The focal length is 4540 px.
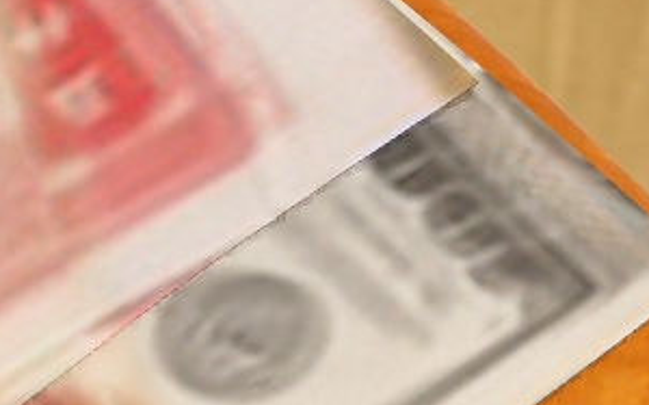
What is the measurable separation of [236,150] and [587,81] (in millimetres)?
147

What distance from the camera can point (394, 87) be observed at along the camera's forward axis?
0.471 meters

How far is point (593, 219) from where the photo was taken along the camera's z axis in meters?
0.460

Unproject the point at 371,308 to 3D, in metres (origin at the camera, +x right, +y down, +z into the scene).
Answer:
(0.005, 0.011, 0.453)

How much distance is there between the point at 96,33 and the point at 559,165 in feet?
0.167

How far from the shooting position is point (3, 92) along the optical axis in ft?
1.541

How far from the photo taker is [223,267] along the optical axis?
457 mm

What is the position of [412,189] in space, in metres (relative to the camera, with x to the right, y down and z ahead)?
(0.009, -0.001, 0.463)

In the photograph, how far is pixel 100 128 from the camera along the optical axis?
0.467 m

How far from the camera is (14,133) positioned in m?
0.466

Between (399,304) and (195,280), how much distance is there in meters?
0.021

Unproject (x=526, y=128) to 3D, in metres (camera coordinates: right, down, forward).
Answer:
(0.021, -0.008, 0.468)

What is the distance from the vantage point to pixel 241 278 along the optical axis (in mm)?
456

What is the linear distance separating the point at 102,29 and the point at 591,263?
0.194 feet

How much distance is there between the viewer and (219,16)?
47.7 centimetres

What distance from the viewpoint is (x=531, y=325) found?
451 mm
